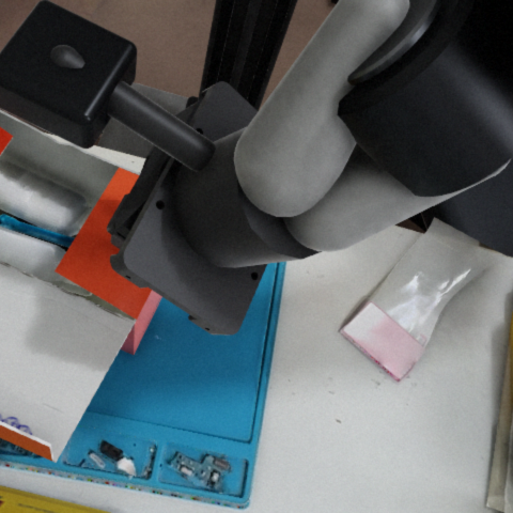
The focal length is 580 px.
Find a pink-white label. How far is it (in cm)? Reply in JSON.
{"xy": [379, 340], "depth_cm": 45.5}
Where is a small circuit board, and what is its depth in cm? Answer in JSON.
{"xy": [208, 473], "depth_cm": 39.9}
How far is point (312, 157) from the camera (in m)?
0.193
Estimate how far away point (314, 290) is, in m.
0.465
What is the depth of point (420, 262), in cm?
48.6
